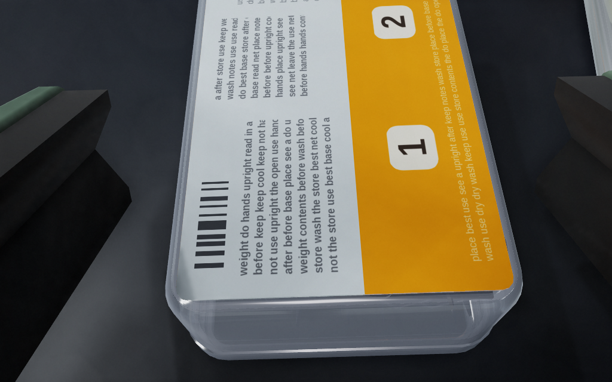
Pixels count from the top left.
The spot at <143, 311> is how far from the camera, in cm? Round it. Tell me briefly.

The spot at <143, 311> has a depth from the camera of 11 cm.

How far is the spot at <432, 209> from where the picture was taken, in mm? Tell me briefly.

In camera coordinates, the spot at <432, 209> has a depth of 81 mm.

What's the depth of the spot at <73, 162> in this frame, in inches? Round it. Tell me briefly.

The spot at <73, 162> is at a depth of 3 in.

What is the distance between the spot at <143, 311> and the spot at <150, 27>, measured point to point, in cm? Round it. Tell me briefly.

The distance separating the spot at <143, 311> and the spot at <150, 27> is roughly 8 cm.

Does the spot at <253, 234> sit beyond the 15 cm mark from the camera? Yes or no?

No

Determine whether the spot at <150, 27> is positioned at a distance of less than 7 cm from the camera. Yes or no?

No

